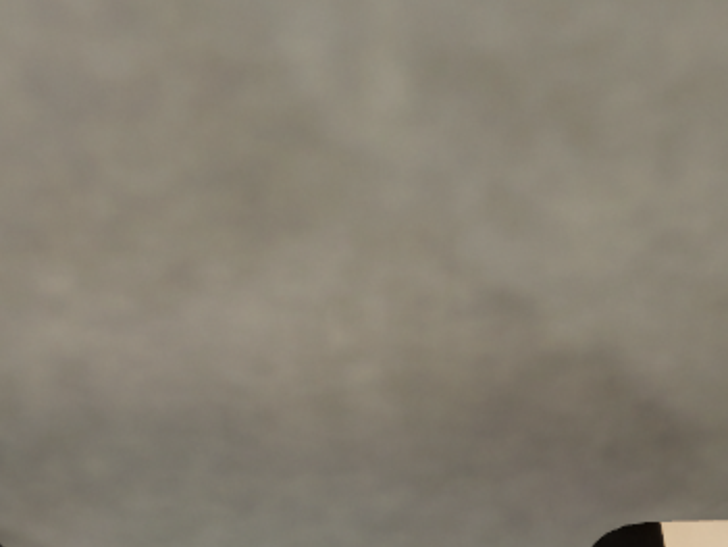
Would you say the spot at [722, 292] lies more than 8 in from where the camera is?

no

Find the real distance, not the image one, between the spot at [693, 17] and the spot at [242, 254]. Give it in inches. Digits only.

1.3

The spot at [365, 192] to the spot at [562, 152], how far (inches)? Digits only.

0.5

